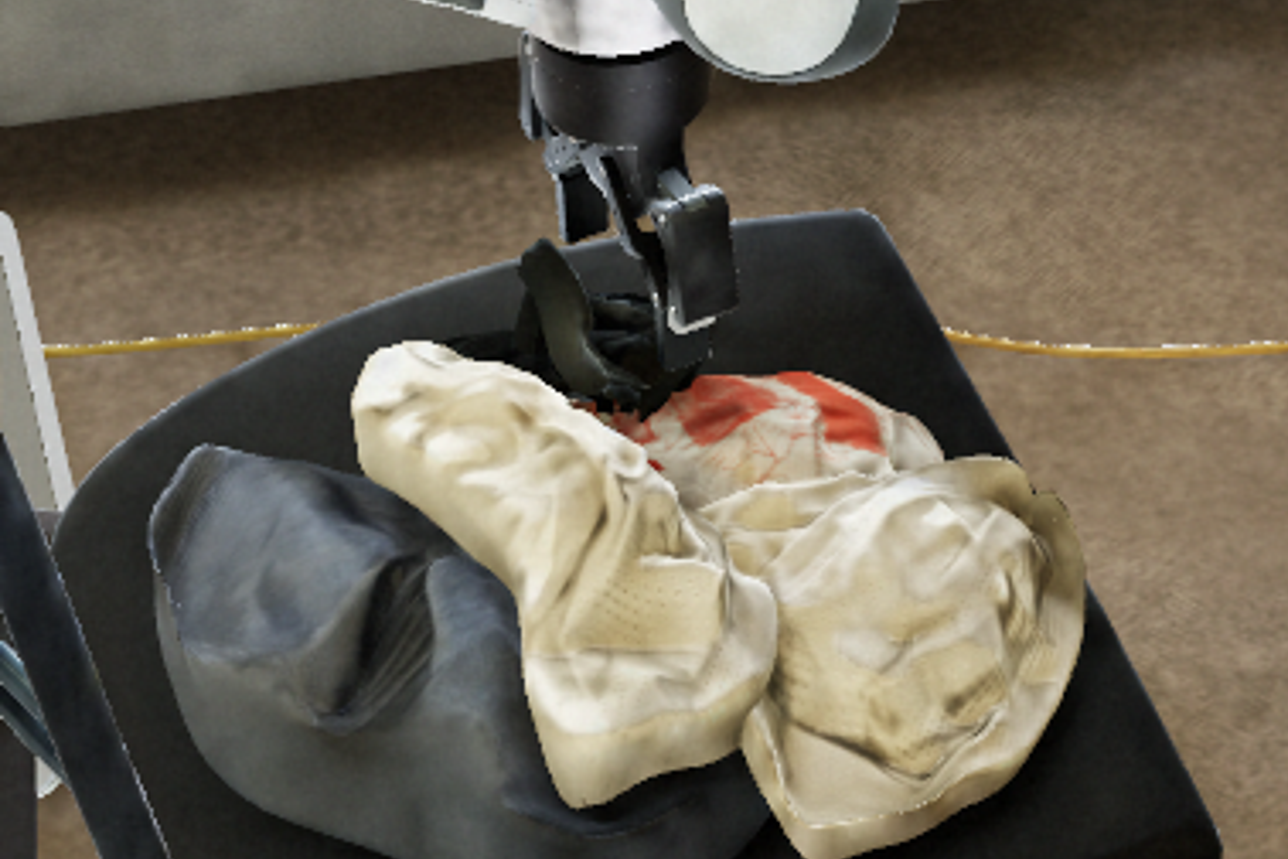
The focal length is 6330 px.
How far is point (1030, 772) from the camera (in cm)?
269.0
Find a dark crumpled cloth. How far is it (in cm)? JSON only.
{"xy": [563, 311], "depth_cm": 269.6}
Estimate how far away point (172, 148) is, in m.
3.74
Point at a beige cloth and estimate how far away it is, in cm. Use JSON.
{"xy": [645, 608], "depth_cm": 260.5}
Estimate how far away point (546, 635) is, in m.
2.59
